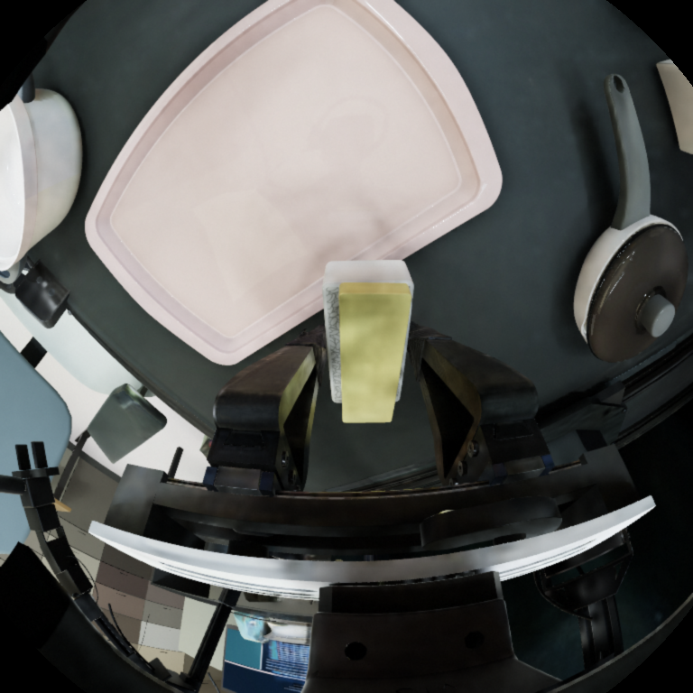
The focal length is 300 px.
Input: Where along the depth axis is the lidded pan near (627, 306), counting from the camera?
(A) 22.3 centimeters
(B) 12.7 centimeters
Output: (B)
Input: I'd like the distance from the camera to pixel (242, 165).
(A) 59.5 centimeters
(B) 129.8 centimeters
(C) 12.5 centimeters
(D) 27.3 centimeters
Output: (C)
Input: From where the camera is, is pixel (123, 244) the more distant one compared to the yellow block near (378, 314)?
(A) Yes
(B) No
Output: (A)
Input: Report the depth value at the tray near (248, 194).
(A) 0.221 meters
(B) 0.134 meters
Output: (B)
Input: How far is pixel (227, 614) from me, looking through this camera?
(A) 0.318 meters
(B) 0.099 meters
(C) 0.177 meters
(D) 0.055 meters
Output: (A)
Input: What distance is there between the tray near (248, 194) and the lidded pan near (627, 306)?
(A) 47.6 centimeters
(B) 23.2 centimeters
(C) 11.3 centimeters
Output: (B)
